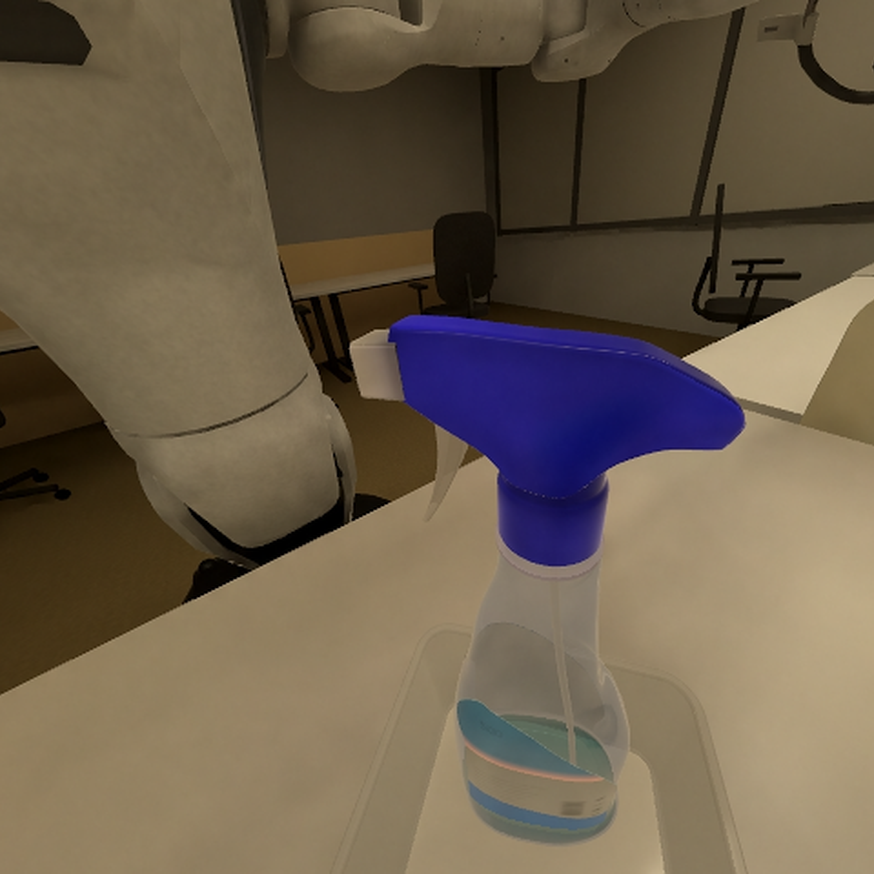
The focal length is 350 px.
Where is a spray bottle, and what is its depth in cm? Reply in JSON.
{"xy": [552, 678], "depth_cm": 12.3}
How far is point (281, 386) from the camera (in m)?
0.389
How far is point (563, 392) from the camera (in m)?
0.074
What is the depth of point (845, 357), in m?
0.470
